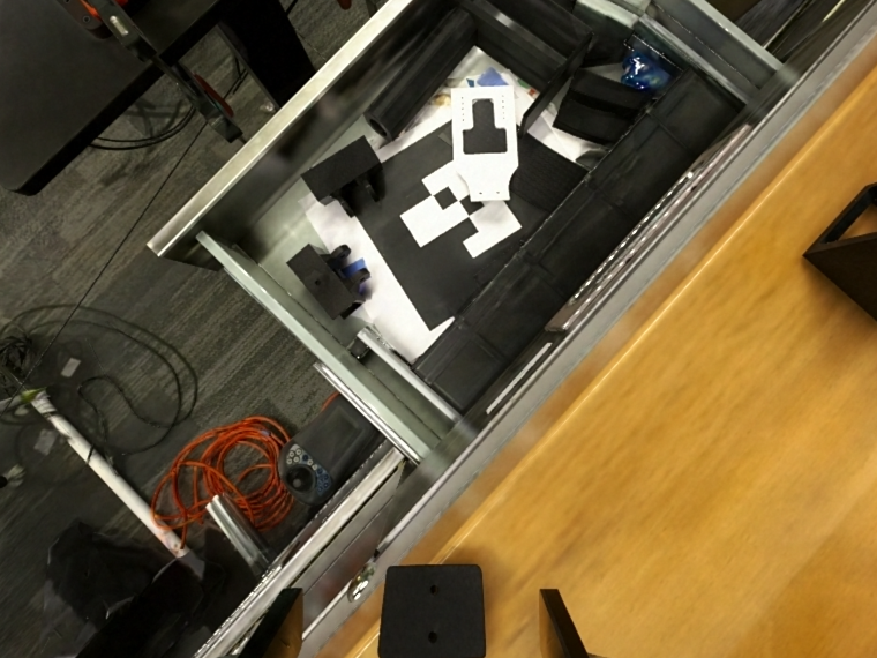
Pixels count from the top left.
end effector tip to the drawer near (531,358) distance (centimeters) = 17
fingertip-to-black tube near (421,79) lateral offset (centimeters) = left: 2
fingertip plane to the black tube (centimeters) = 23
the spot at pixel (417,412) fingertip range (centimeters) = 25
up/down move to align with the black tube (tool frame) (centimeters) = up: 36
